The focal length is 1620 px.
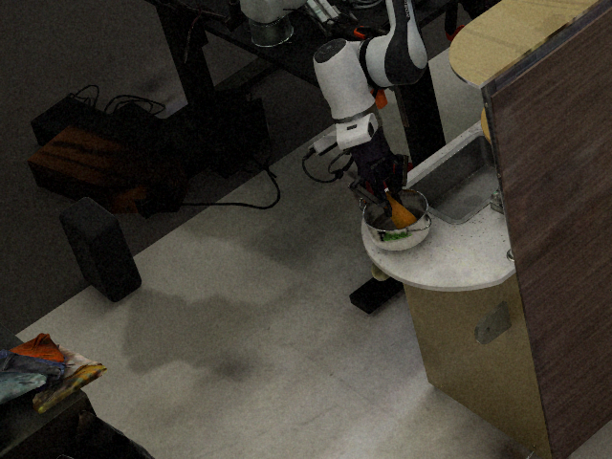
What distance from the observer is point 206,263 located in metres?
4.159

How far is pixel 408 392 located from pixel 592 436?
440 millimetres

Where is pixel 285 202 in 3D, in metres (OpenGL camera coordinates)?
(-0.054, 0.072, -4.277)

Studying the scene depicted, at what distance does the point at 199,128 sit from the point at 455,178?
131.0cm

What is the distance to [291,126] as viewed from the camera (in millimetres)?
4532

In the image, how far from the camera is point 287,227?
4.196m

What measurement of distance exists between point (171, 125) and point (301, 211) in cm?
58.1

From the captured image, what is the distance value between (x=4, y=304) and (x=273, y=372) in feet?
2.745

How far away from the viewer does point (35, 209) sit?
14.788ft

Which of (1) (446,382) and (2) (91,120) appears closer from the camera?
(1) (446,382)

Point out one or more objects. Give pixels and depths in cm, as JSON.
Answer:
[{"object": "crumpled cloths", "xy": [50, 378], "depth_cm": 317.2}]

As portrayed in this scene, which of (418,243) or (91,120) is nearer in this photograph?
(418,243)

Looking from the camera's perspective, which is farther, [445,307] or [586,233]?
[445,307]

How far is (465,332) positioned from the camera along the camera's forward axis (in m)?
3.358

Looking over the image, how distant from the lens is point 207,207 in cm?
433.6

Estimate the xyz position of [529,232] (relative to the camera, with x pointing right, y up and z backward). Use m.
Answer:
(0.414, -0.006, -3.007)

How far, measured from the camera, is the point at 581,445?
341.5 centimetres

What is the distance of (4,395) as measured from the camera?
10.251ft
